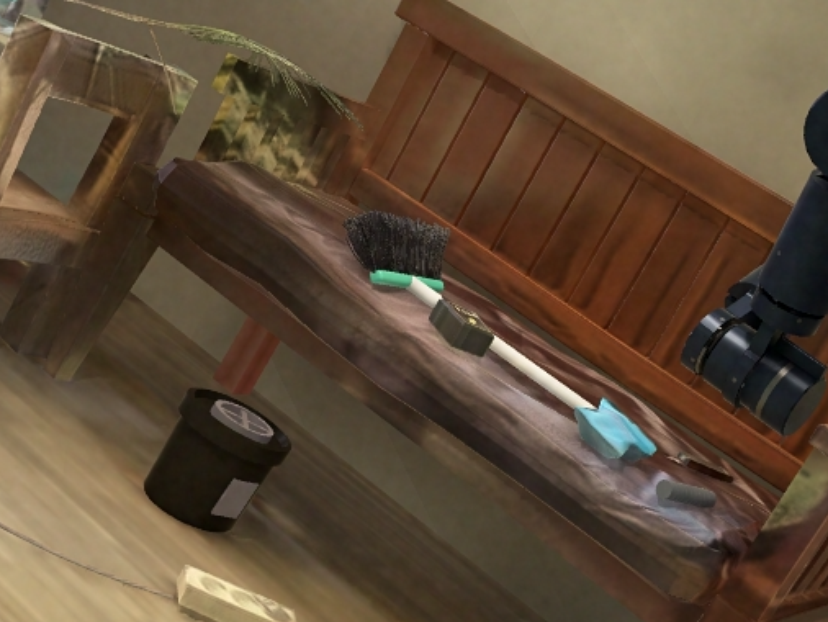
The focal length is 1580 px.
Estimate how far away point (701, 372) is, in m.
1.692
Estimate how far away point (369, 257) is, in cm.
232.3
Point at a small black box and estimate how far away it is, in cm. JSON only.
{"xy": [447, 320], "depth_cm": 225.4}
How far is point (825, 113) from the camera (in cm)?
141.0
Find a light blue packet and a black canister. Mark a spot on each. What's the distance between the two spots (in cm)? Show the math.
Light blue packet: at (632, 447), depth ≈ 212.1 cm
Black canister: at (211, 429), depth ≈ 227.5 cm
Difference across the image ≈ 58.3 cm
Depth difference = 227.5 − 212.1 = 15.4 cm
Total distance = √(difference across the image² + depth difference²) = √(58.3² + 15.4²) = 60.3 cm
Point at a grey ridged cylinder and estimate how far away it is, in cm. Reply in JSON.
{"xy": [665, 486], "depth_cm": 203.9}
